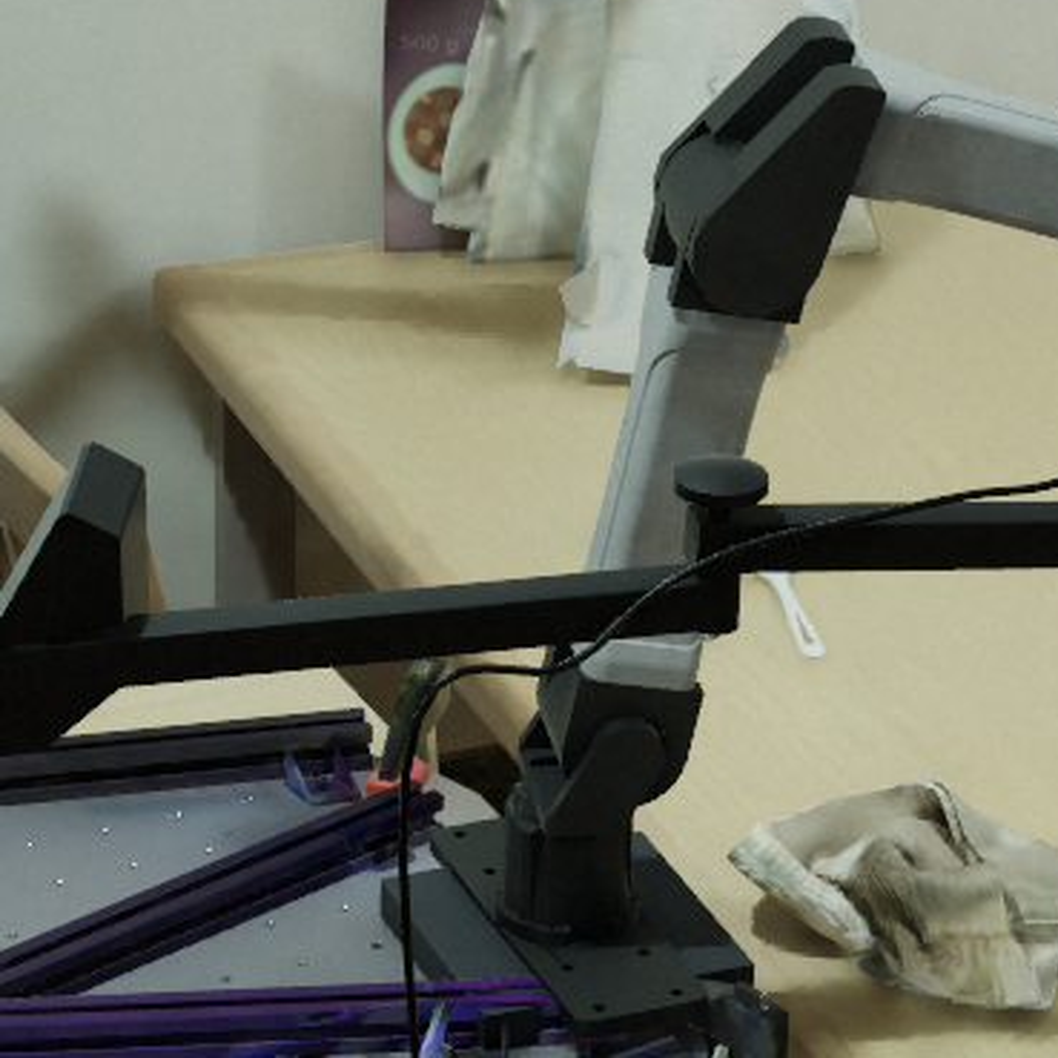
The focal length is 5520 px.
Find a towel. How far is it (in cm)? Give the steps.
Location: (913, 918)
Edge pixels: (865, 971), (960, 799)
Span in pixels = √((960 - 865)² + (971 - 799)²) = 196 px
True span ≈ 10.3 cm
Depth = focal length × true span / span in pixels = 5520 × 10.3 / 196 = 290.1 cm
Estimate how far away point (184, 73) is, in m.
3.602
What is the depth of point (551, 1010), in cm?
262.8
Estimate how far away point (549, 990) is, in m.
2.633
